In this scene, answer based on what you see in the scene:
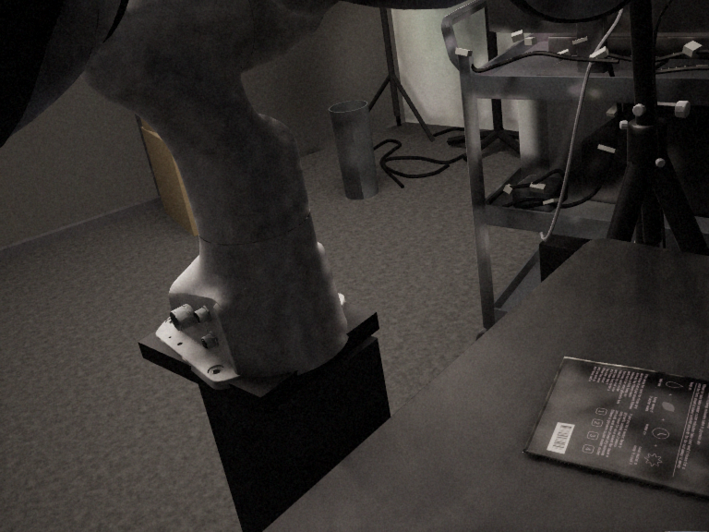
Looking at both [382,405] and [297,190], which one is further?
[382,405]

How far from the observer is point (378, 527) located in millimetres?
575

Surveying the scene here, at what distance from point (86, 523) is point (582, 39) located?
1.590m

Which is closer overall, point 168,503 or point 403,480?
point 403,480

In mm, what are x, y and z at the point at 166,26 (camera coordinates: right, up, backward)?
(-139, 177, -569)

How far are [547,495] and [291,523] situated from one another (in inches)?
7.73

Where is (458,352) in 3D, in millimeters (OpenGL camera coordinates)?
(299, -249, -2214)

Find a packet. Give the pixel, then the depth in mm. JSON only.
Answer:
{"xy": [593, 409], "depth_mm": 646}

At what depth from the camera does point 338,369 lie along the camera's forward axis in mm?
775

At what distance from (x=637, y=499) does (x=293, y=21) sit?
0.453 metres

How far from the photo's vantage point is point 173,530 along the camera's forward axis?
5.765 ft

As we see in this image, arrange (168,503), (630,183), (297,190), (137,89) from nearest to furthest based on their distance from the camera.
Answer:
1. (137,89)
2. (297,190)
3. (630,183)
4. (168,503)

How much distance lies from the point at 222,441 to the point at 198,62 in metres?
0.434

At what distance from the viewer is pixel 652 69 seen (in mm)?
1001

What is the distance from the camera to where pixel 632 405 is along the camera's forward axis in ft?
2.110

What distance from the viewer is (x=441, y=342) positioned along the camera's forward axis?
7.463 ft

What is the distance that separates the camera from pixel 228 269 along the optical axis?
28.11 inches

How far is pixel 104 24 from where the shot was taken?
306mm
